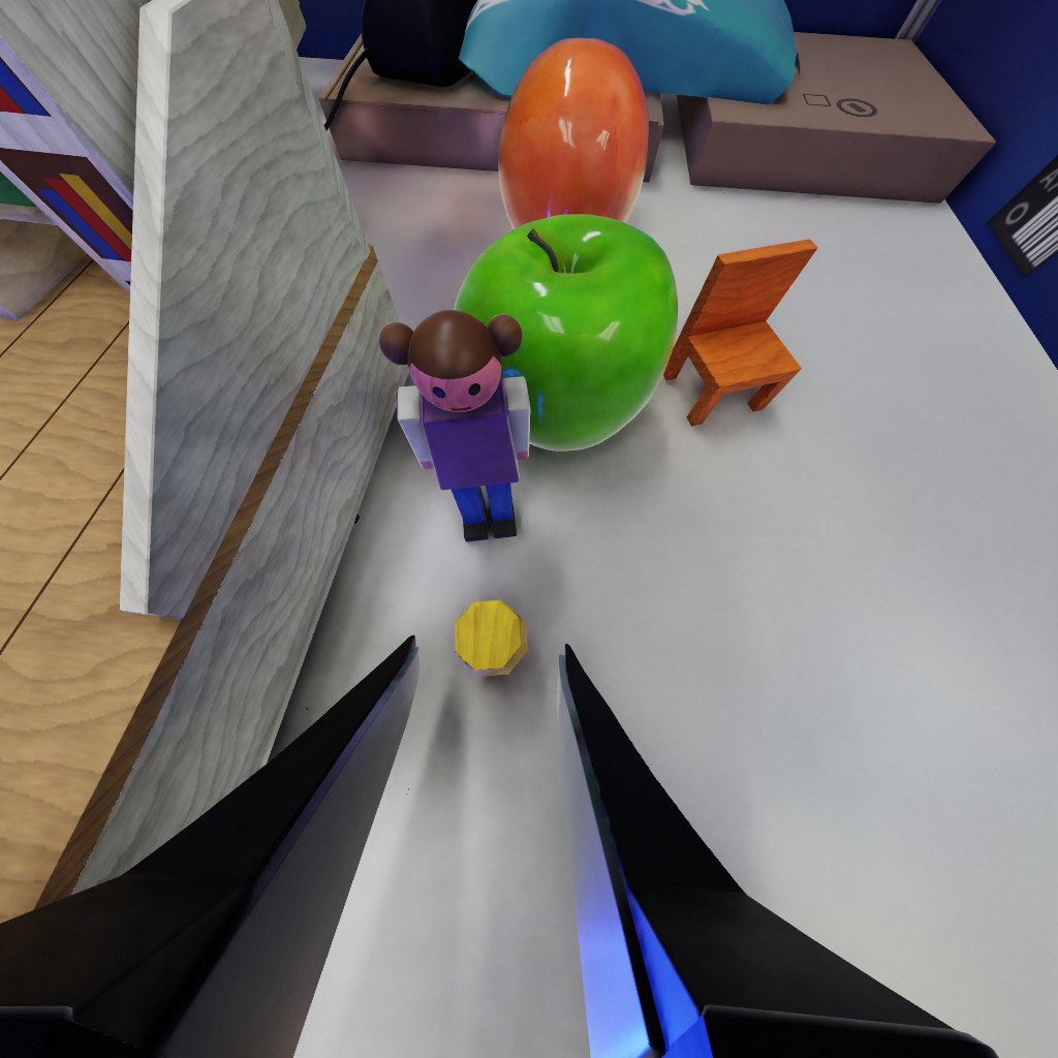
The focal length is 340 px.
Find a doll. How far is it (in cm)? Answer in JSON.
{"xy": [462, 353], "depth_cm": 6.5}
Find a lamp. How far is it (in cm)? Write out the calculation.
Pixel: (478, 641)
Edges: (466, 664), (514, 611)
Size in the image = sqrt((514 - 466)^2 + (664 - 611)^2) = 72 px
True size ≈ 1.9 cm
Distance = focal length * true size / size in the image = 340 * 1.9 / 72 = 9.0 cm
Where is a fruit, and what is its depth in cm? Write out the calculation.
Pixel: (543, 152)
Edges: (501, 133), (648, 133)
Size in the image = 648 - 501 = 147 px
True size ≈ 6.7 cm
Distance = focal length * true size / size in the image = 340 * 6.7 / 147 = 15.5 cm
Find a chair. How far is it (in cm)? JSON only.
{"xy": [733, 302], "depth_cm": 14.3}
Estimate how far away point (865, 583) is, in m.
0.14
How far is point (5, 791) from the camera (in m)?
0.07
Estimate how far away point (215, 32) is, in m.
0.07
